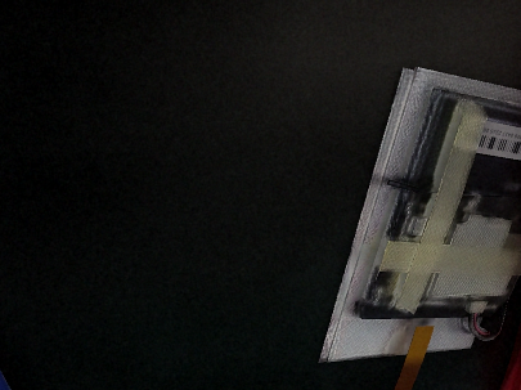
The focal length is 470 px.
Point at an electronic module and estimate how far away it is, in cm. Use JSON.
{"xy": [470, 158], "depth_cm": 20.9}
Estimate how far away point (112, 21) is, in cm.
15.1
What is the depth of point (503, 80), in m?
0.215
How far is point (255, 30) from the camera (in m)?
0.168
